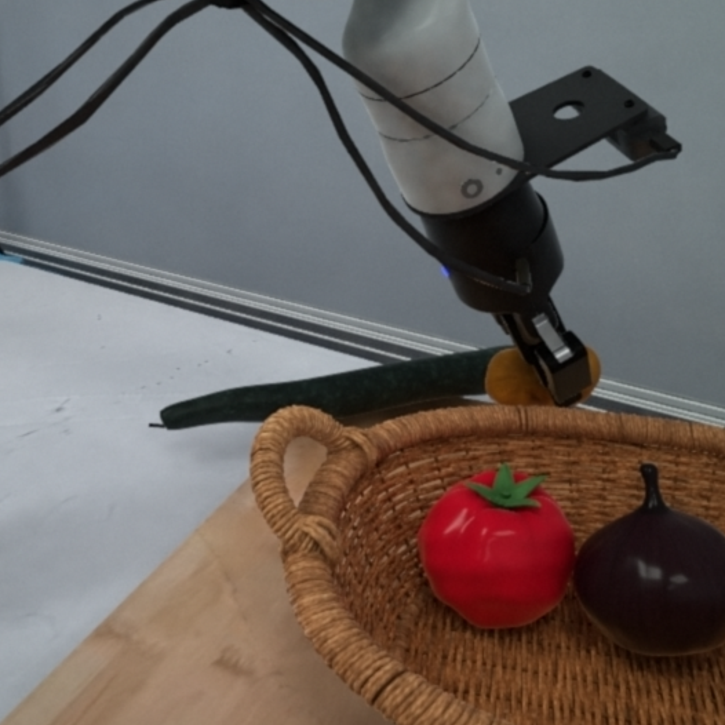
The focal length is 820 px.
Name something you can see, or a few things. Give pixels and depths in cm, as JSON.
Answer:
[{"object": "red tomato", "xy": [520, 543], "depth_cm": 40.5}, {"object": "dark purple eggplant", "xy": [630, 564], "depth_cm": 39.3}, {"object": "dark green cucumber", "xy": [349, 400], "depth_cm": 66.4}]

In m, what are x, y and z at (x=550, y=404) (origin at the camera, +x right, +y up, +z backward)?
(0.141, -0.031, -0.616)

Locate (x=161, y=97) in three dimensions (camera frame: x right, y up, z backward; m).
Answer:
(-0.299, 0.395, -1.197)

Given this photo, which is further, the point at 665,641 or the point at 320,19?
the point at 320,19

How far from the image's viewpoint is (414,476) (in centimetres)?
47.4

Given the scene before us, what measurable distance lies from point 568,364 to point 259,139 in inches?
28.69

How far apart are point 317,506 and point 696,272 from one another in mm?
615

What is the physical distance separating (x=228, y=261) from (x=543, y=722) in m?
0.941

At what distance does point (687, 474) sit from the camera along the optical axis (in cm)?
49.0

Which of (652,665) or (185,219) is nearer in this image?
(652,665)

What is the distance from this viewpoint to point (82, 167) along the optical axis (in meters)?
1.344

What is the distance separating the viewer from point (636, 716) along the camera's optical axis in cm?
38.7

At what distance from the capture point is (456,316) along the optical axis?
1028mm

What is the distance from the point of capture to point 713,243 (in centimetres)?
83.6

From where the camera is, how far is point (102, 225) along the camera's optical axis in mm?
1357

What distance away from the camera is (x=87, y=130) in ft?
4.296

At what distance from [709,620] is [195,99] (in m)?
1.011
